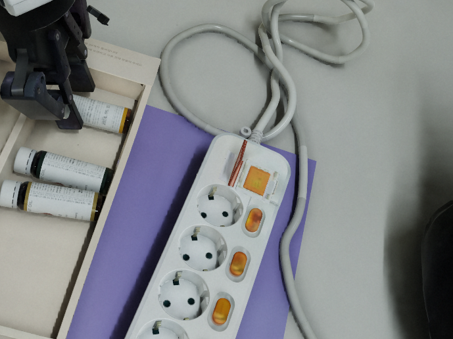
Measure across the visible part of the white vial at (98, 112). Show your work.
Real size ≈ 2.3 cm
Edges: (95, 127), (102, 101)
Size in pixels = √((102 - 95)² + (127 - 101)²) = 27 px
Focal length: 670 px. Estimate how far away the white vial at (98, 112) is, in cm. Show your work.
Depth = focal length · real size / size in pixels = 670 · 2.3 / 27 = 57.1 cm
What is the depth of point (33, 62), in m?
0.49
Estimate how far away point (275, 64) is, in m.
0.67
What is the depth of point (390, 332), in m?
0.57
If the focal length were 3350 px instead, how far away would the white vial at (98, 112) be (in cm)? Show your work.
Depth = focal length · real size / size in pixels = 3350 · 2.3 / 27 = 285.4 cm
